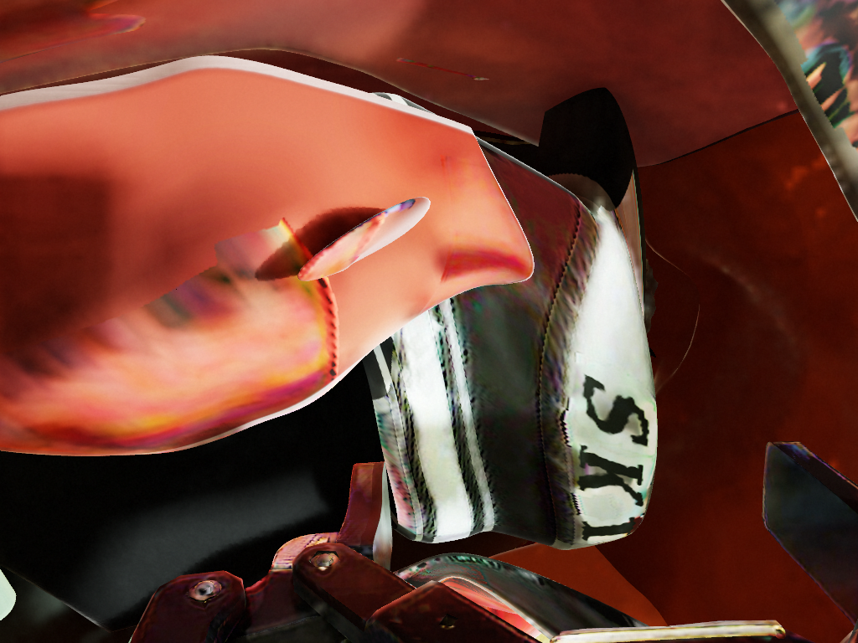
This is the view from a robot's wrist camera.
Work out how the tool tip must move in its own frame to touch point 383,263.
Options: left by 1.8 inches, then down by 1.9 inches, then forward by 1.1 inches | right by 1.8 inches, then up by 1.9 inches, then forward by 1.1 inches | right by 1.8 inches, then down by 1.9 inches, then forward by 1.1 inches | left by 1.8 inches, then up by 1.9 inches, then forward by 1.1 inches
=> left by 1.8 inches, then up by 1.9 inches, then forward by 1.1 inches
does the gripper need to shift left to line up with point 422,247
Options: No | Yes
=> Yes
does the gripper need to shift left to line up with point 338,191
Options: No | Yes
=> Yes
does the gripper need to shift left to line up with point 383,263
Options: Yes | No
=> Yes
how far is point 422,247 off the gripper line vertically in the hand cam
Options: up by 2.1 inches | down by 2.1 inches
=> up by 2.1 inches
